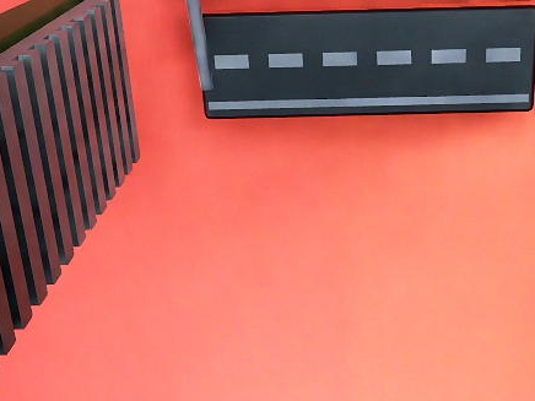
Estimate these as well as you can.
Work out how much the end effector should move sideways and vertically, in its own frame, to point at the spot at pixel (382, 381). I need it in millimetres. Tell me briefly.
Go 3 mm to the right and 62 mm down.
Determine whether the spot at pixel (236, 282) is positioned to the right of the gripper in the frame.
no
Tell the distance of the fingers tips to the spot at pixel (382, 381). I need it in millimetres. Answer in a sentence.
Measured from the fingertips, the spot at pixel (382, 381) is 65 mm away.
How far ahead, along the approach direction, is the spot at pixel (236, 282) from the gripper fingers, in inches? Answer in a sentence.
The along-axis distance from the fingertips to the spot at pixel (236, 282) works out to 0.7 in.
